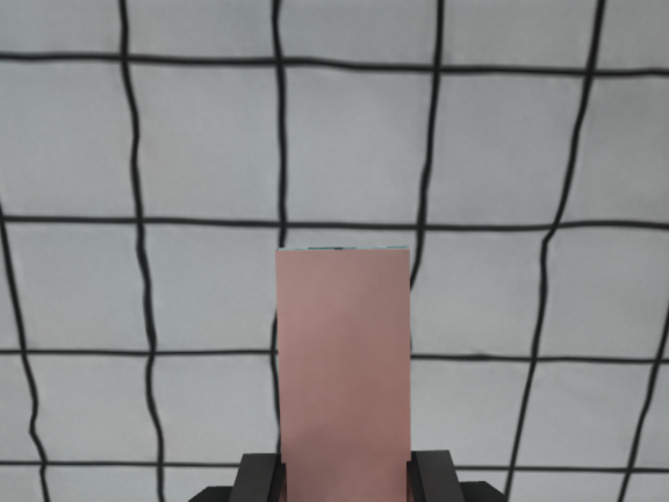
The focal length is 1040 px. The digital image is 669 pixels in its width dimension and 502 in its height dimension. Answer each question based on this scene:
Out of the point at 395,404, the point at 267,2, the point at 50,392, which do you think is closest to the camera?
the point at 395,404

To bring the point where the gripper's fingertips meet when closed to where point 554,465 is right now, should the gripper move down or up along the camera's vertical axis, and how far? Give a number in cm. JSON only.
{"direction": "down", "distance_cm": 2.8}

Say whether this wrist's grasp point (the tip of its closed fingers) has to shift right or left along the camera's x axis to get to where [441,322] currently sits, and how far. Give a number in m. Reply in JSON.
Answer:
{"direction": "right", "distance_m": 0.029}

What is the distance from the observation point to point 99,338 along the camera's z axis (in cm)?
29.9

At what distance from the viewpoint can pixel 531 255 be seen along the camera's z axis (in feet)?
0.926

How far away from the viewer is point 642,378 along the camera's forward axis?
30.8cm

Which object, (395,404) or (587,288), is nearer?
(395,404)

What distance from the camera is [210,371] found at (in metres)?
0.306

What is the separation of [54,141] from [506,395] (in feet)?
0.493

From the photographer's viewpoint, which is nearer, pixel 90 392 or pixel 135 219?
pixel 135 219

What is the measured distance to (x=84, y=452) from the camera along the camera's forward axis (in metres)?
0.326

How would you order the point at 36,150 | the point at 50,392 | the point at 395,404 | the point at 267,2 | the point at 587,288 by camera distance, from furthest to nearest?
the point at 50,392 → the point at 587,288 → the point at 36,150 → the point at 267,2 → the point at 395,404

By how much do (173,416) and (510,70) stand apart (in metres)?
0.147

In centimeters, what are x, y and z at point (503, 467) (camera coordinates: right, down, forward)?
(5.4, 6.9, 33.0)

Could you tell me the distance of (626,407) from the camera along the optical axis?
315 mm

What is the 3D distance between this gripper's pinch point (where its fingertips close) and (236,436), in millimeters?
175

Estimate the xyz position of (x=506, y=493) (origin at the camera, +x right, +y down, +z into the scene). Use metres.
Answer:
(0.056, 0.079, 0.337)

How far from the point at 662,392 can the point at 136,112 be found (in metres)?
0.176

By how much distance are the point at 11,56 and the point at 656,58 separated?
155mm

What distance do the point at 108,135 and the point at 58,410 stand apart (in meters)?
0.098

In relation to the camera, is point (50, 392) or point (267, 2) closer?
point (267, 2)

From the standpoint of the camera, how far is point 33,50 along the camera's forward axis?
24.8cm

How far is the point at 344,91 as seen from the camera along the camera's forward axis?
0.833ft

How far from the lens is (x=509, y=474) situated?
0.332 metres

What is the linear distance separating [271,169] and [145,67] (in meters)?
0.040

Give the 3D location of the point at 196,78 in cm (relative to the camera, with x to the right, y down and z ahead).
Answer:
(-3.3, -4.2, 25.2)

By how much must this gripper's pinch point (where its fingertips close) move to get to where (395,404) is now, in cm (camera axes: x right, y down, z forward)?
(0.7, -1.9, -0.4)
